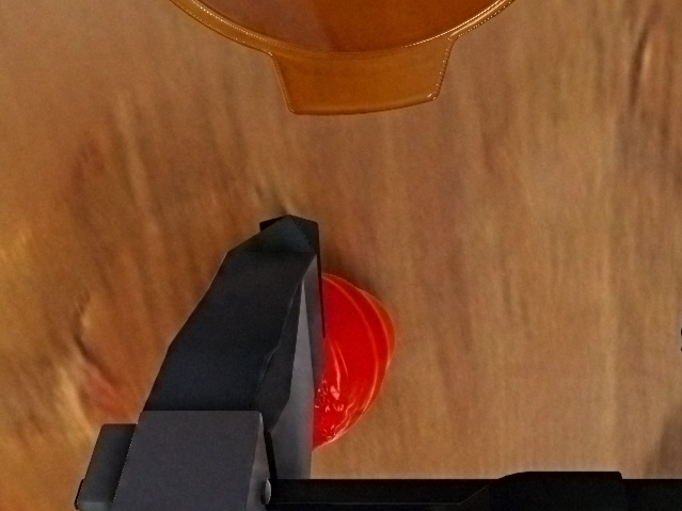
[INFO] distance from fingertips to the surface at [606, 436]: 6.7 inches
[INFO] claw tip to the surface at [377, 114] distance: 3.3 inches
